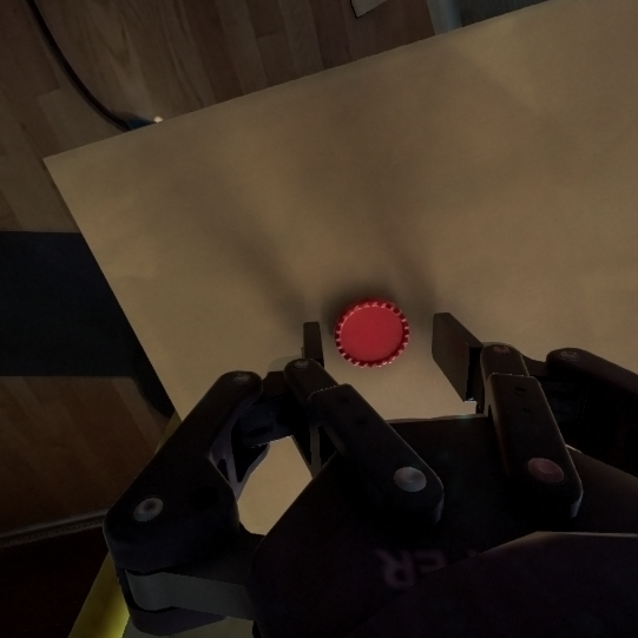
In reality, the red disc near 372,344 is 33 millimeters wide.
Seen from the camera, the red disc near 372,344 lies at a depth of 171 millimeters.
